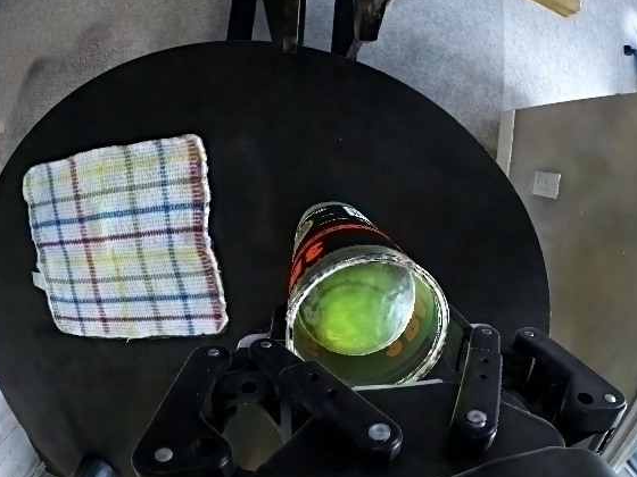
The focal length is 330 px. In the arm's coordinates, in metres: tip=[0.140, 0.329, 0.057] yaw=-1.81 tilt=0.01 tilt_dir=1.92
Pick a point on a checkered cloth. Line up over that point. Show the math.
Checkered cloth: pixel (118, 256)
Going straight down, the gripper lands at: (344, 278)
Offset right in the image ≈ -0.260 m
Offset up in the image ≈ -0.028 m (measured in the arm's xy plane; from this camera angle, the point appears above the landing spot)
Image right, in the arm's axes = (cos(yaw), sin(yaw)) = (cos(-1.81), sin(-1.81)) = (-0.237, -0.972)
Image up, in the arm's axes = (-sin(yaw), cos(yaw)) = (0.972, -0.237)
Move = offset right × image right + offset up × image up = -0.260 × (-0.237, -0.972) + (-0.028) × (0.972, -0.237) = (0.034, 0.259) m
Goal = tip + move = (0.140, 0.329) + (0.034, 0.259) = (0.174, 0.588) m
Length of the move = √(0.034² + 0.259²) = 0.261 m
Lined up before moving (within 0.02 m)? 0.261 ≥ 0.02, so no
